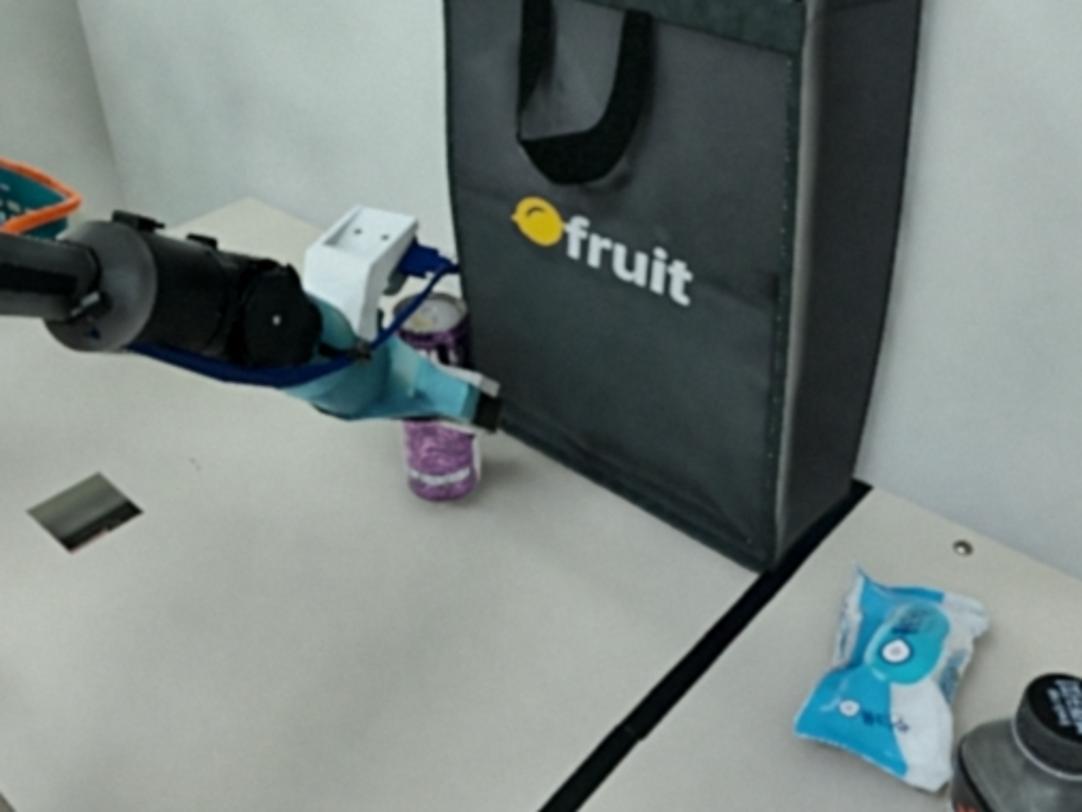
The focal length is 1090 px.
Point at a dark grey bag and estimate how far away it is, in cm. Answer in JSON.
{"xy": [699, 193], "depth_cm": 64.8}
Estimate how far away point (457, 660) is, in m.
0.698
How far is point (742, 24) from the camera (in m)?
0.569
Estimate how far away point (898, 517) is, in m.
0.798
